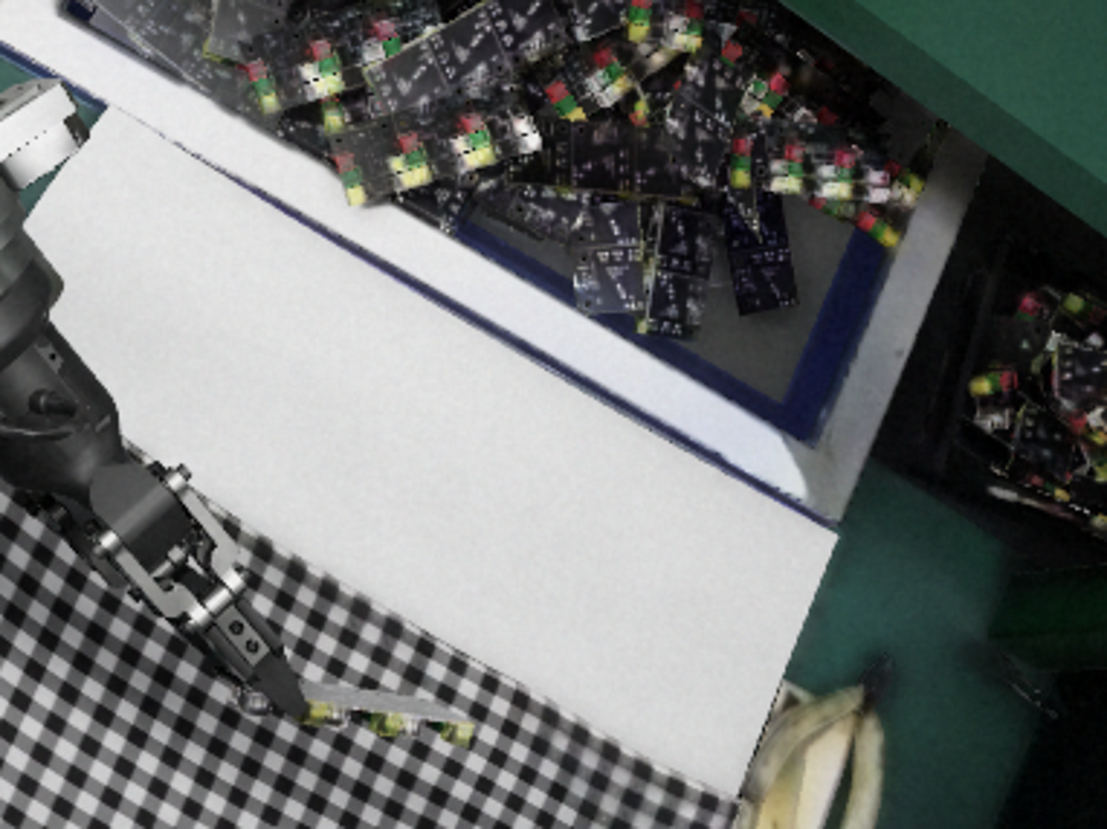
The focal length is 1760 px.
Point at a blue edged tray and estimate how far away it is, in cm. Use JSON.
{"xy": [804, 430], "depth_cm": 100.0}
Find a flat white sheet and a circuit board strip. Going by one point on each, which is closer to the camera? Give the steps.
Flat white sheet: pixel (143, 250), depth ≈ 88.1 cm
Circuit board strip: pixel (372, 702), depth ≈ 71.4 cm
Depths: 71.4 < 88.1
Closer: circuit board strip
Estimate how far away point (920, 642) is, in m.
1.01
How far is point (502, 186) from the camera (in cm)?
93.7
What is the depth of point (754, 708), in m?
0.97
